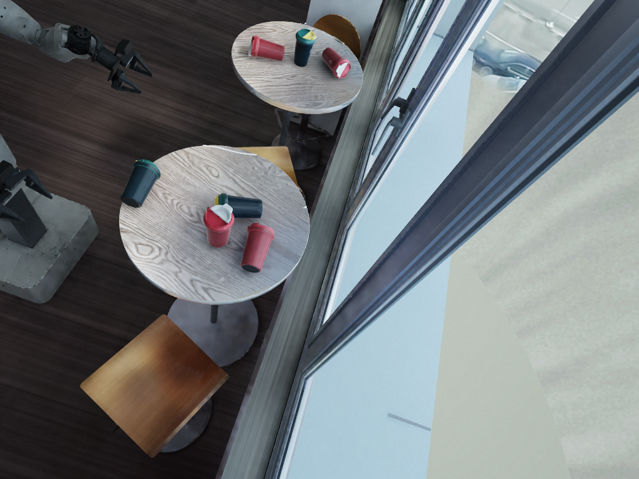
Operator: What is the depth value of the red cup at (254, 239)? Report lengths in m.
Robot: 1.23 m
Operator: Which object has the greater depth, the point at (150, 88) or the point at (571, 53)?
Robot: The point at (150, 88)
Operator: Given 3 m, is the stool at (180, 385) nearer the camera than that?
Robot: Yes
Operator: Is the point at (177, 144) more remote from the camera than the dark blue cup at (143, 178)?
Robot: Yes
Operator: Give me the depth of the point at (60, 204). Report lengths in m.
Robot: 2.09 m
